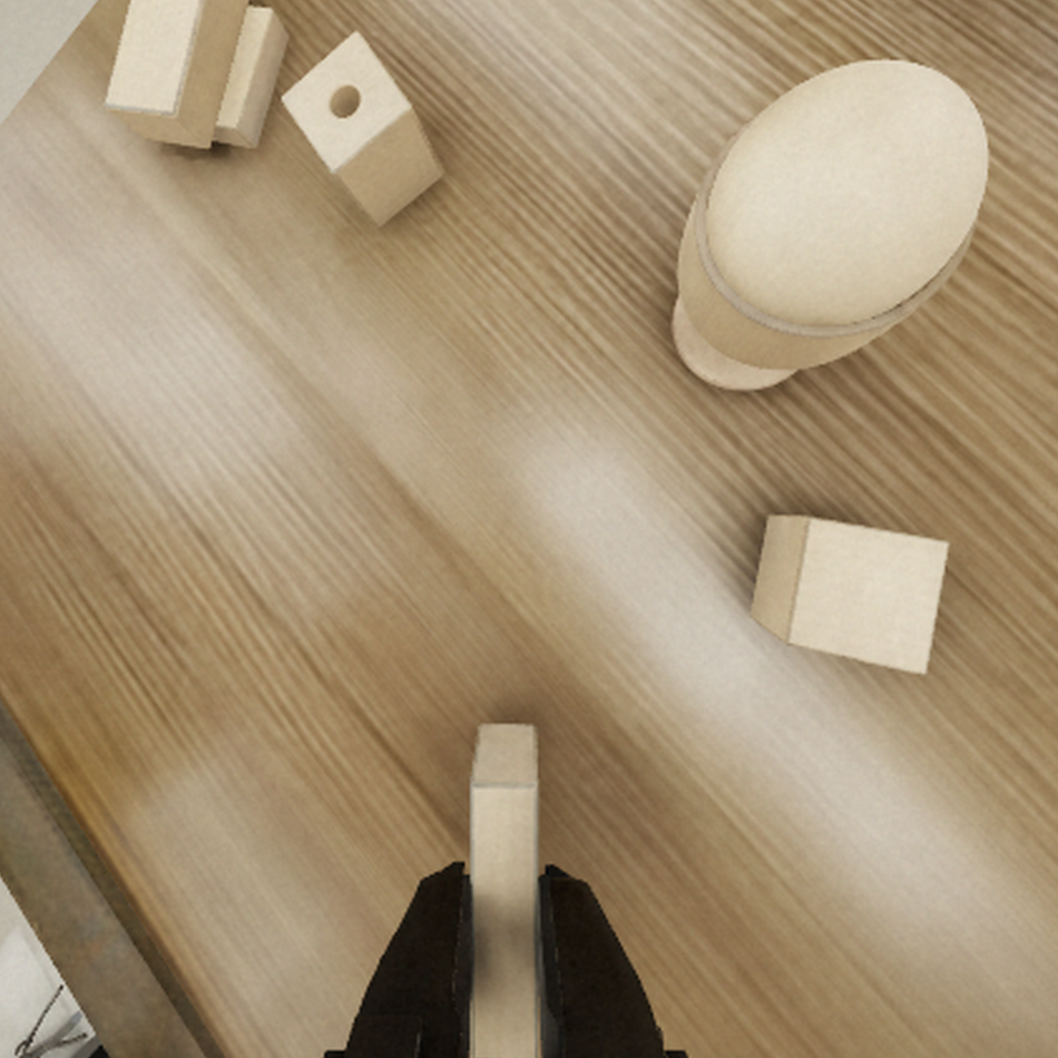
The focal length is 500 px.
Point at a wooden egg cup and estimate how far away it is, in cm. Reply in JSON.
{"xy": [757, 355], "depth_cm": 10.6}
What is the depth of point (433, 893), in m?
0.108
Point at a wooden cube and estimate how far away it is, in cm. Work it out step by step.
Pixel: (883, 571)
Edges: (836, 655), (859, 525)
Size in the image = sqrt((859 - 836)^2 + (655 - 525)^2) = 132 px
True size: about 3.0 cm
Distance = focal length * true size / size in the image = 500 * 3.0 / 132 = 11.4 cm
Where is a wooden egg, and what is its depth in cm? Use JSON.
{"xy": [910, 169], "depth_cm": 7.2}
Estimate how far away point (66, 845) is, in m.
0.190
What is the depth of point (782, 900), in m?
0.142
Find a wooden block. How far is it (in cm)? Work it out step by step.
Pixel: (506, 787)
Edges: (472, 893), (537, 893)
Size in the image = 537 - 472 = 65 px
True size: about 1.4 cm
Distance = focal length * true size / size in the image = 500 * 1.4 / 65 = 10.8 cm
